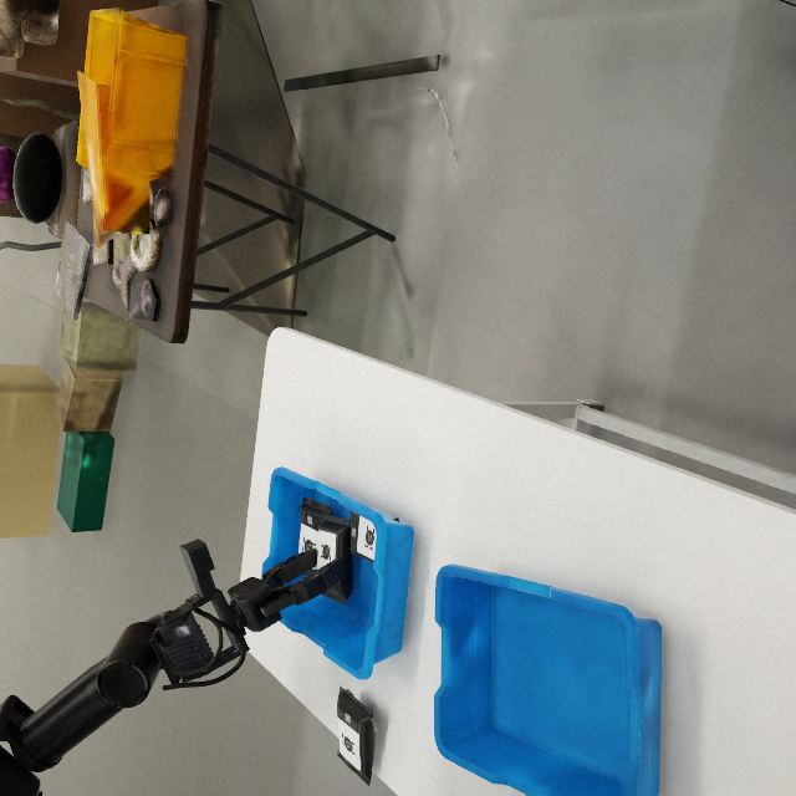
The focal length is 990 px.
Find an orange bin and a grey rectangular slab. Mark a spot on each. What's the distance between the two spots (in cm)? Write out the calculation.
Orange bin: at (143, 148), depth: about 209.4 cm
Grey rectangular slab: at (74, 254), depth: about 265.5 cm
Gap across the image: about 36.0 cm
Depth gap = 265.5 - 209.4 = 56.1 cm
Straight-line distance = sqrt(gap across the image^2 + depth gap^2) = sqrt(36.0^2 + 56.1^2) = 66.7 cm
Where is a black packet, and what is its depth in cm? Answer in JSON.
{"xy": [353, 731], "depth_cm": 145.3}
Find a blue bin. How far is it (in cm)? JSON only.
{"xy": [586, 726], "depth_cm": 113.0}
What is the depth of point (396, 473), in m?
1.441
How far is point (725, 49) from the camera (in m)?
1.864
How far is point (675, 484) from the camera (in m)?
1.032
